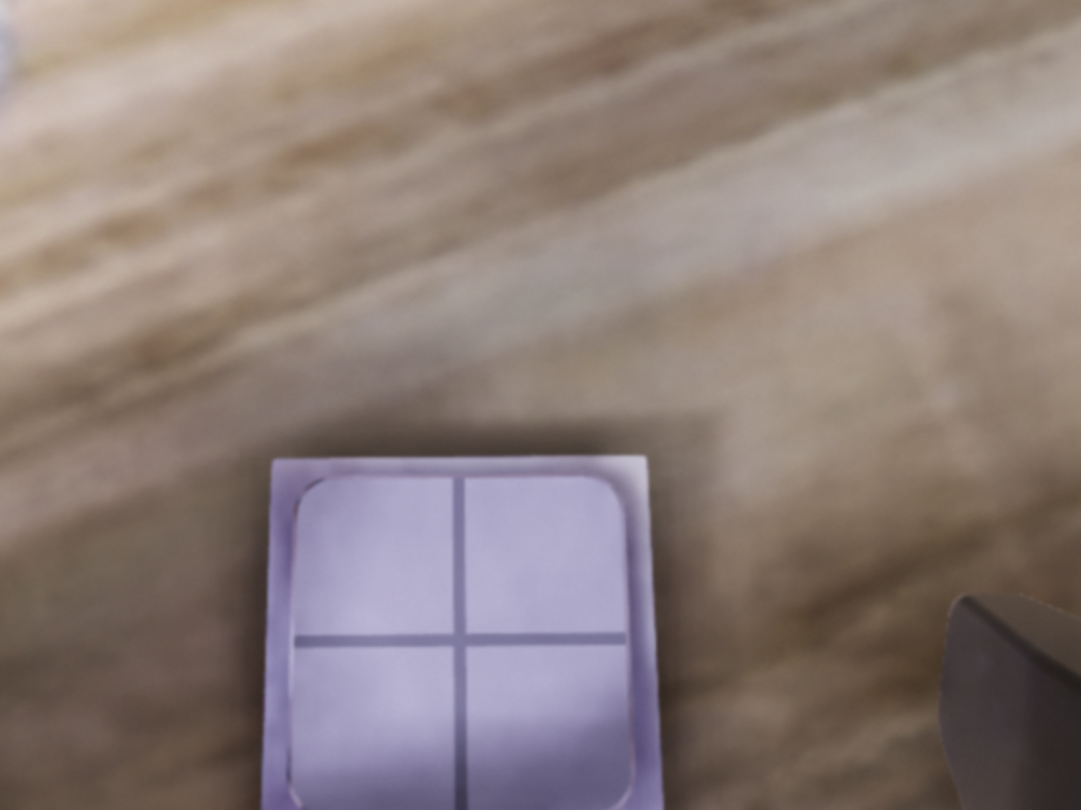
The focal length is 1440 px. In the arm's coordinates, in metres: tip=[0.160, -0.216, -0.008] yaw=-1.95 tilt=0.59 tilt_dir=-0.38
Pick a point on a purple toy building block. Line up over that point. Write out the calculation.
Purple toy building block: pixel (427, 589)
Spot straight below the gripper: (463, 688)
Offset right in the image ≈ -0.003 m
Offset up in the image ≈ 0.007 m
Image right, in the arm's axes = (cos(yaw), sin(yaw)) = (cos(-1.95), sin(-1.95)) = (-0.370, -0.929)
Image up, in the arm's axes = (-sin(yaw), cos(yaw)) = (0.929, -0.370)
Move = offset right · image right + offset up · image up = -0.003 · (-0.370, -0.929) + 0.007 · (0.929, -0.370) = (0.008, 0.000) m
Target = tip + move = (0.160, -0.216) + (0.008, 0.000) = (0.168, -0.216) m
Length of the move = √(0.008² + 0.000²) = 0.008 m
Lined up to begin with (within 0.02 m)? 0.008 < 0.02, so yes
